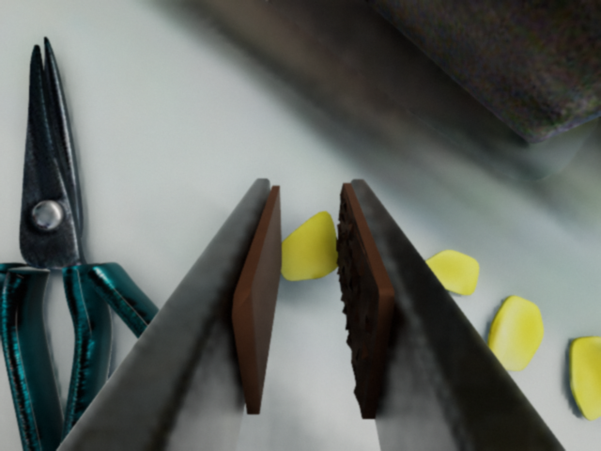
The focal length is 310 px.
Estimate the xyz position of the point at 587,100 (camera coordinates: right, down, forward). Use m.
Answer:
(0.077, -0.034, 0.083)

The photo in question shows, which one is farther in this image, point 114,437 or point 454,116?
point 454,116

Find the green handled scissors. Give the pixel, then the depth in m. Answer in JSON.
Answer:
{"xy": [45, 150], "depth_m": 0.107}

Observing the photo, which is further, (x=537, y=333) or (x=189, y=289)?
(x=537, y=333)

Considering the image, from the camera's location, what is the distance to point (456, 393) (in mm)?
26

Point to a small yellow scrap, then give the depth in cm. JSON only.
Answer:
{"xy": [520, 341], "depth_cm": 10.5}

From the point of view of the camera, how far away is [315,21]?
0.376 ft

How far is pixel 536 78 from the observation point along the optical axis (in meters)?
0.085

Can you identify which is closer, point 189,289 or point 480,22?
point 189,289

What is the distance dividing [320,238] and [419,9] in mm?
75

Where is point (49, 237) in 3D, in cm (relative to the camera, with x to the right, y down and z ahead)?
(-8.5, 0.4, 10.5)

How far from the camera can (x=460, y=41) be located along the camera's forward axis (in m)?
0.092

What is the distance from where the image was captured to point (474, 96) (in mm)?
110

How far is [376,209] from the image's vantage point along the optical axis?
6.2 centimetres

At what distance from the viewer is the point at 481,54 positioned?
90 millimetres

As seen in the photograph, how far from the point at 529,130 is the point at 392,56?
53 millimetres

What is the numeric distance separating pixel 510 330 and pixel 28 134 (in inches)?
7.05

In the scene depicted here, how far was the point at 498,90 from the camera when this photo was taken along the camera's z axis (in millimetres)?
99

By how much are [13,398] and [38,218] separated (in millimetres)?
59
